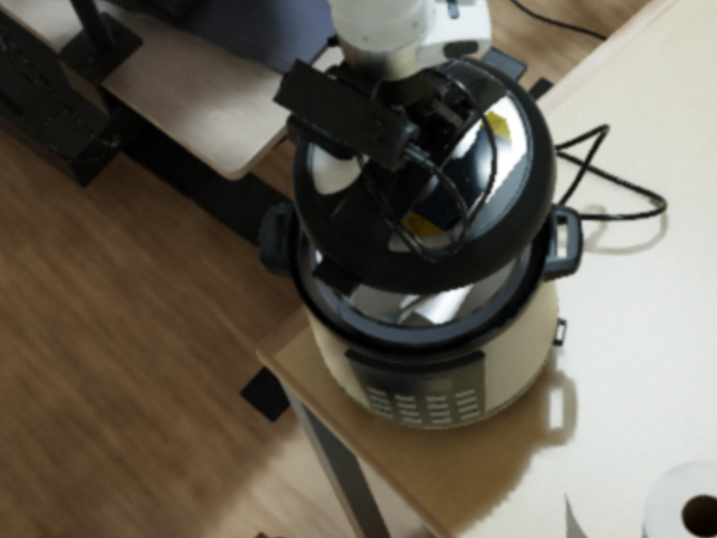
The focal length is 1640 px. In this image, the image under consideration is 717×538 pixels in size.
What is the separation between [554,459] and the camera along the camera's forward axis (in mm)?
1787

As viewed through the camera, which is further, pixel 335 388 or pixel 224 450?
pixel 224 450

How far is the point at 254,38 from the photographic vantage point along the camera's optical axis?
2.023 metres

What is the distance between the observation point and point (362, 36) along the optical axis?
1362mm

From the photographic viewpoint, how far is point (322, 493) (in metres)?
2.588

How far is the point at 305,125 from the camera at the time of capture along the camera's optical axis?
1638 mm

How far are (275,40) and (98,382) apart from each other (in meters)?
0.917

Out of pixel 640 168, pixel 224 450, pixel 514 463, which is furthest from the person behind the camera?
pixel 224 450

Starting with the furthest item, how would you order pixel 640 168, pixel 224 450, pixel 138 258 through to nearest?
pixel 138 258, pixel 224 450, pixel 640 168

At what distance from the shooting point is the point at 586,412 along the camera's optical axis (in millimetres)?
1806

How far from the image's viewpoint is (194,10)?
205.6 cm

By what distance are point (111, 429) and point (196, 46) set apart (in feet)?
2.837

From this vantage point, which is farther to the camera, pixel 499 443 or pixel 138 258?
pixel 138 258

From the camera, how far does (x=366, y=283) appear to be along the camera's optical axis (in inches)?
63.07

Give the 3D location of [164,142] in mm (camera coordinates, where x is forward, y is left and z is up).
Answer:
(2865, 339, 222)

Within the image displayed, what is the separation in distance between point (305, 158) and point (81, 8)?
1.594 feet

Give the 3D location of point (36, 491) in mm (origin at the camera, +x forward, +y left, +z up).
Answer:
(2656, 522, -362)

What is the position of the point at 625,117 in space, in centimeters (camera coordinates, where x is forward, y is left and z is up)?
(197.0, -32.2, 18.2)

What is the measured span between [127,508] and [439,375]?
111.1 cm

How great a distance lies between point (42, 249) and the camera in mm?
2863

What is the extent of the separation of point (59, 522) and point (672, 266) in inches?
47.27

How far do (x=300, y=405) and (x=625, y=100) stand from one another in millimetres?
538
